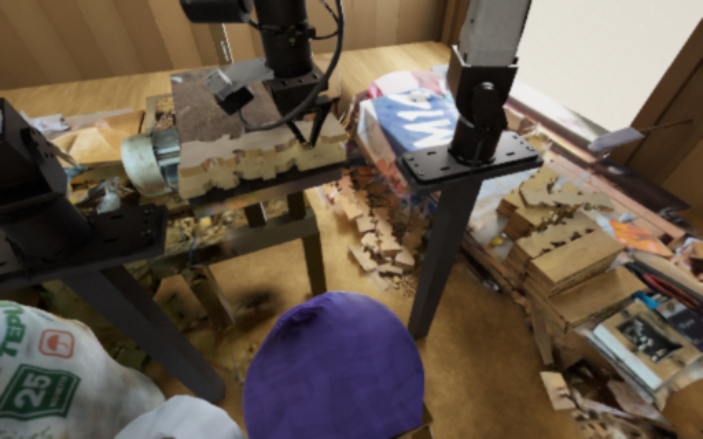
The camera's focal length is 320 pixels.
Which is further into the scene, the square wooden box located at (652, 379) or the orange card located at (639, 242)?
The orange card
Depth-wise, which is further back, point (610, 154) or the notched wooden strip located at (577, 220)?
Point (610, 154)
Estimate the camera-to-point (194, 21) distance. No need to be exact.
14 inches
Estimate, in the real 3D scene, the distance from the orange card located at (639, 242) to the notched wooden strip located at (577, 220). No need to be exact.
9 inches
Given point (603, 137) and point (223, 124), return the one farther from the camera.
Point (603, 137)
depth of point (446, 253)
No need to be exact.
25 inches
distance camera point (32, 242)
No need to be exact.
13 inches
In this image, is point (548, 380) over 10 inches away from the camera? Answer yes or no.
Yes
